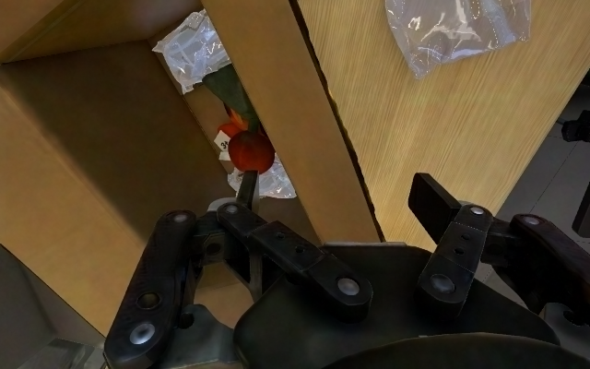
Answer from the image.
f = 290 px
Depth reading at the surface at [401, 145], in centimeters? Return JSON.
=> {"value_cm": 53.1}
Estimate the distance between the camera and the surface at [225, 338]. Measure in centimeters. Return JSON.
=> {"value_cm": 7.4}
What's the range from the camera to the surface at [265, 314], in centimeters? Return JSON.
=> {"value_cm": 7.5}
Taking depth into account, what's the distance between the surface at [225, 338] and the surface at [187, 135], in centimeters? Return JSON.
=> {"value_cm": 47.9}
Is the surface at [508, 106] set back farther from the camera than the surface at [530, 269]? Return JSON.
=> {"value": true}
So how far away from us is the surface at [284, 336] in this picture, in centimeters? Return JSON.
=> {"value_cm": 6.9}
